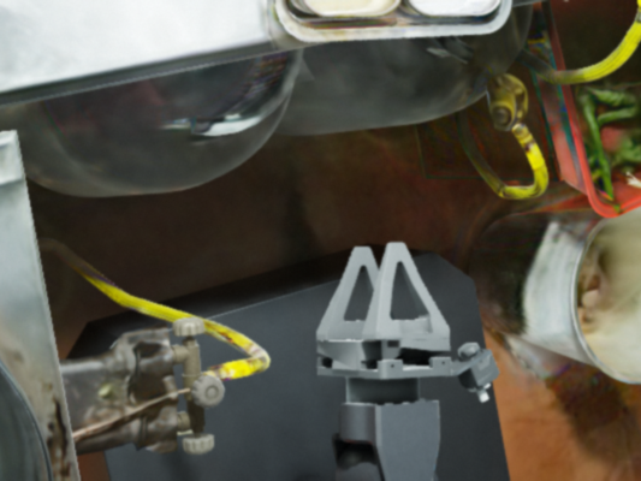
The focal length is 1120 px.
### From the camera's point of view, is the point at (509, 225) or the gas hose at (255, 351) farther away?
point at (509, 225)

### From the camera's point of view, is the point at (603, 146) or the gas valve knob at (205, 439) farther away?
point at (603, 146)

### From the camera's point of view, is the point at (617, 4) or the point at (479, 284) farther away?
point at (479, 284)

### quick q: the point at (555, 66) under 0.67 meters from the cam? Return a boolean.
false

